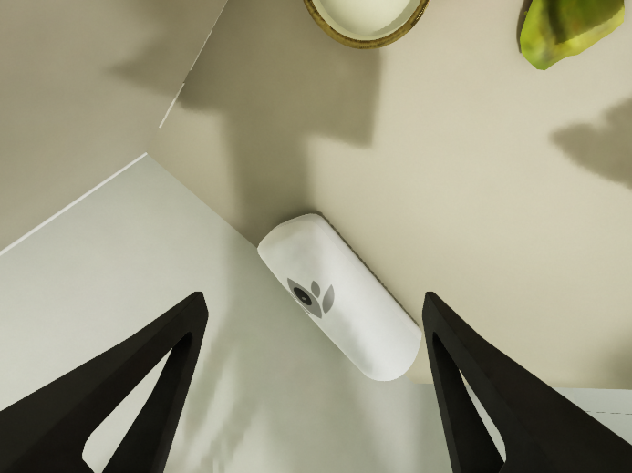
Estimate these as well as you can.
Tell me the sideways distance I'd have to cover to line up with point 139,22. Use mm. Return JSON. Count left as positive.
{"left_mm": 83}

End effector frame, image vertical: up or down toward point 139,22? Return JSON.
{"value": "up"}

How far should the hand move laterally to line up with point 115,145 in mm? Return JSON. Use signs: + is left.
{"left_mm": 167}

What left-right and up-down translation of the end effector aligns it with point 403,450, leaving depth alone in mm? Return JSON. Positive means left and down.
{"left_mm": -94, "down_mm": 389}

